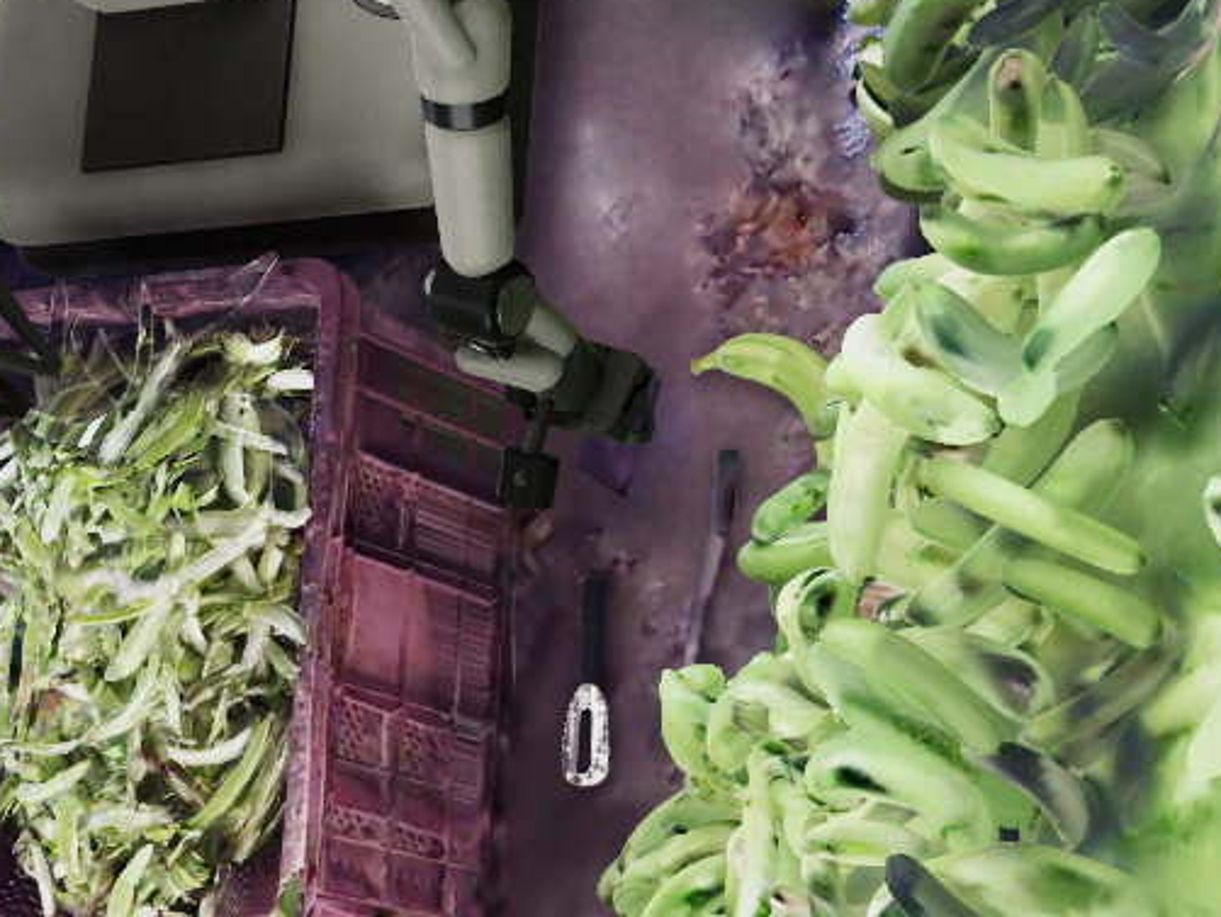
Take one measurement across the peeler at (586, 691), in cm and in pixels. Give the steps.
Physical size ≈ 16.2 cm
Edges: (586, 579), (586, 785)
Apparent size = 785 − 579 = 206 px
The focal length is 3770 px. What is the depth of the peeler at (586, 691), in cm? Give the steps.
Depth = focal length × physical size / apparent size = 3770 × 16.2 / 206 = 296.5 cm
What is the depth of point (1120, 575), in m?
2.18
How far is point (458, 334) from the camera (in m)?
2.80
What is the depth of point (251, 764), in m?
2.77
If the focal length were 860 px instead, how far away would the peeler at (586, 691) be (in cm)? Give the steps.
Depth = focal length × physical size / apparent size = 860 × 16.2 / 206 = 67.6 cm
